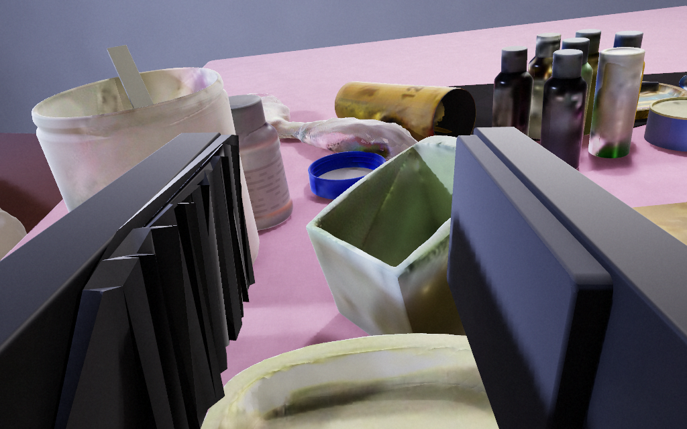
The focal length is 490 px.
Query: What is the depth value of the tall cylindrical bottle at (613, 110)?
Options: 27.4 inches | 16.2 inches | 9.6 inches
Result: 16.2 inches
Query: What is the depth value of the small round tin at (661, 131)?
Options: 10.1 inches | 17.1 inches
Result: 17.1 inches
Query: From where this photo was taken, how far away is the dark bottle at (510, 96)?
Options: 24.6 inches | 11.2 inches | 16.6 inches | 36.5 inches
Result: 16.6 inches
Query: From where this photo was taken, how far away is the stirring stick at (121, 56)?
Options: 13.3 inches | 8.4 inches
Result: 13.3 inches
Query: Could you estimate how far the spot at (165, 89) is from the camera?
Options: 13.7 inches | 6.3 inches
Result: 13.7 inches
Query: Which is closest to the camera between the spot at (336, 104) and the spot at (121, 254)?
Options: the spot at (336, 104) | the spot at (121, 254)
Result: the spot at (121, 254)
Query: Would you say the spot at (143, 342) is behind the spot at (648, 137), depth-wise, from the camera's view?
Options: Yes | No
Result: No
